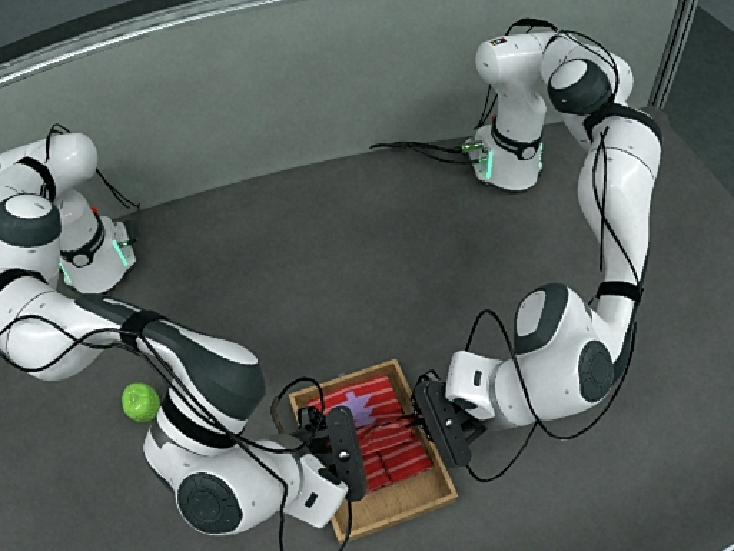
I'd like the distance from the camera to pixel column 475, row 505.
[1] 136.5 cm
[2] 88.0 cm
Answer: 2
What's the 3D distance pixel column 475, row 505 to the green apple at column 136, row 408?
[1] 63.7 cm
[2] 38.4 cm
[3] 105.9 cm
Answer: 1
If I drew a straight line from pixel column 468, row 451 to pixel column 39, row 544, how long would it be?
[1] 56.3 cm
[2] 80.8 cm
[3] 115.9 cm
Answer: 2
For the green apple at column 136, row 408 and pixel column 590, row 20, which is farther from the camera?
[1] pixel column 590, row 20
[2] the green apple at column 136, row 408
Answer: 1
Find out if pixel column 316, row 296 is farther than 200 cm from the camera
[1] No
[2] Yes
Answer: 1
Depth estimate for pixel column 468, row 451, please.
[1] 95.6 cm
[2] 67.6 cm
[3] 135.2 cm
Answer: 2
